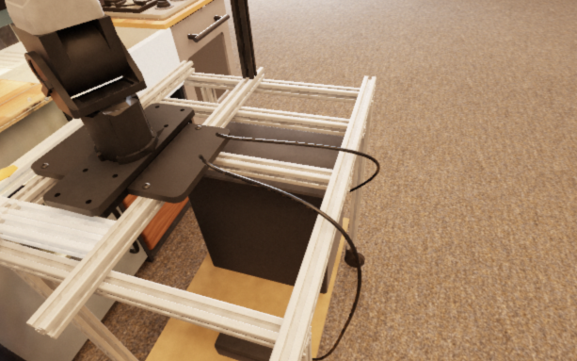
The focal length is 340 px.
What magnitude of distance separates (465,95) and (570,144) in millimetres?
458

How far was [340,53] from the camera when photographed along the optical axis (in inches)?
77.05

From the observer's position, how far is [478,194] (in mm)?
1070

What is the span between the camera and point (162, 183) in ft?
1.235

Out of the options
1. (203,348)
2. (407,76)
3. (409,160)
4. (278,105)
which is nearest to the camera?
(203,348)

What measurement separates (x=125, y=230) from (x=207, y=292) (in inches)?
15.14

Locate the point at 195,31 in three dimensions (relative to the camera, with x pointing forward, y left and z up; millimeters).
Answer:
(956, 262, 419)

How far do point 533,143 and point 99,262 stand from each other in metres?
1.446

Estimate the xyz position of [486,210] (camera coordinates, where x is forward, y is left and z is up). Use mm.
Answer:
(1019, -604, -92)

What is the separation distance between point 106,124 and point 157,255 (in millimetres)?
703

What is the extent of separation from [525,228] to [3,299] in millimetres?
1233

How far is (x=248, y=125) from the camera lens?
0.632m

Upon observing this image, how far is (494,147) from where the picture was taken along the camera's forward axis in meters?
1.240

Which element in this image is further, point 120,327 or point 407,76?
point 407,76

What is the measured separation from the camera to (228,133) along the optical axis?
0.442m

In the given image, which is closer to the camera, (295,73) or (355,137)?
(355,137)

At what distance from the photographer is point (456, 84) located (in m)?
1.607

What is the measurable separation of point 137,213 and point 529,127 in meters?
1.488

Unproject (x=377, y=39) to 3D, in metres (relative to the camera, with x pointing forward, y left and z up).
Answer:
(2.084, -0.554, 0.874)

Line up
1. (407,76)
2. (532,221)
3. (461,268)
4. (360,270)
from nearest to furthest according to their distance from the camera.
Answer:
(360,270), (461,268), (532,221), (407,76)

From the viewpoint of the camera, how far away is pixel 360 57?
1902mm

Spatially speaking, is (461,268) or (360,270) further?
(461,268)

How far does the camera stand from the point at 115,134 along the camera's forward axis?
0.361 metres
